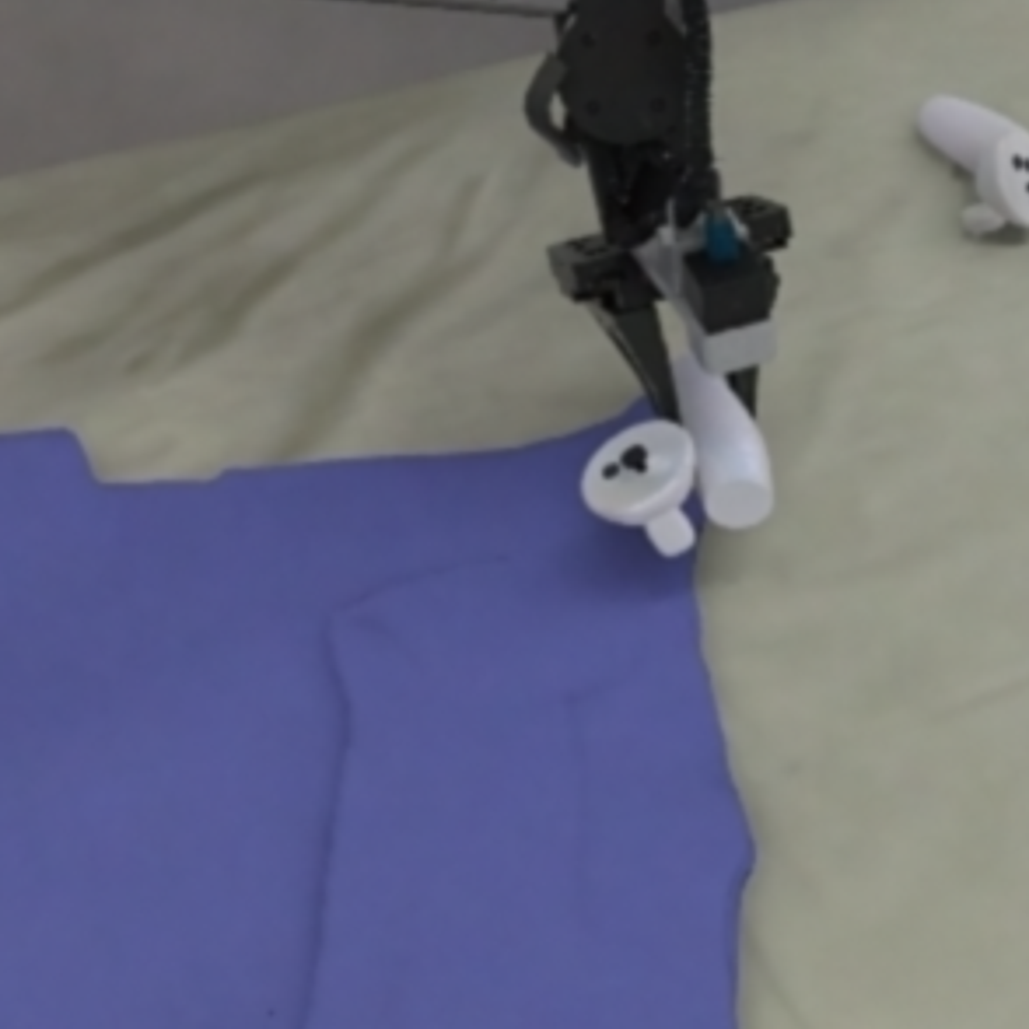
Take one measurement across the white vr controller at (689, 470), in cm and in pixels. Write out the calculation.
Physical size ≈ 6.8 cm
Opposite edges: (637, 426), (753, 524)
Size in pixels = sqrt((753 - 637)^2 + (524 - 426)^2) = 152 px
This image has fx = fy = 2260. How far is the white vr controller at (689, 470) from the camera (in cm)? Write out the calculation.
Distance = focal length * physical size / size in pixels = 2260 * 6.8 / 152 = 101.1 cm
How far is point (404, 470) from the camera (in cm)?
112.2
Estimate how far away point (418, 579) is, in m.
1.055
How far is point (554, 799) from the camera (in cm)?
96.4
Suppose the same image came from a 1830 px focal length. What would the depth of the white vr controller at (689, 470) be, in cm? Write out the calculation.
Distance = focal length * physical size / size in pixels = 1830 * 6.8 / 152 = 81.9 cm
